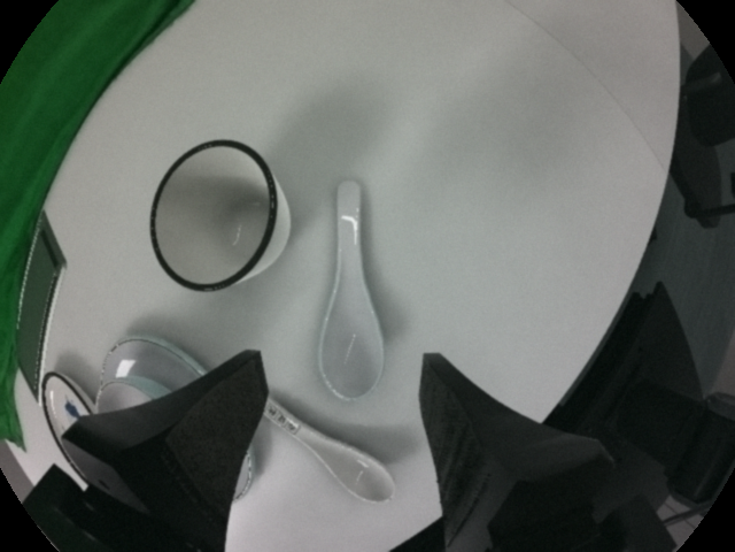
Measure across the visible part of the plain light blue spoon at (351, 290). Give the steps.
Actual span ~ 14.4 cm
Edge pixels: (351, 180), (351, 399)
Apparent span = 399 - 180 = 219 px
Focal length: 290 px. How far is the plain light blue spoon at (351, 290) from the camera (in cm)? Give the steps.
Depth = focal length * actual span / apparent span = 290 * 14.4 / 219 = 19.1 cm
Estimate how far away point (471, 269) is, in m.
0.195
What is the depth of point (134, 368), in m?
0.190
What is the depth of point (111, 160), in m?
0.192
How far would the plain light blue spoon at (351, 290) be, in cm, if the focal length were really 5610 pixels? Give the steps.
Depth = focal length * actual span / apparent span = 5610 * 14.4 / 219 = 368.9 cm
